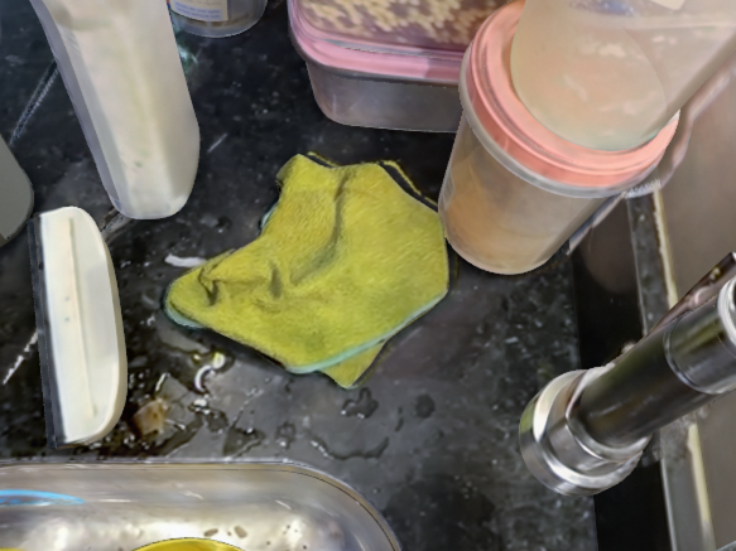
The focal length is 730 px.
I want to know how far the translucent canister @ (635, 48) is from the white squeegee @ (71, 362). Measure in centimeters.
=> It comes to 34.7 cm.
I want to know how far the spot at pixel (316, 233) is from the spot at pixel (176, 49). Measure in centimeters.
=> It comes to 13.6 cm.
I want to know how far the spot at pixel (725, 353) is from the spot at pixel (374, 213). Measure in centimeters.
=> It comes to 32.5 cm.
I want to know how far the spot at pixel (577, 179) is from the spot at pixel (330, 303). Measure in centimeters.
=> It comes to 17.4 cm.
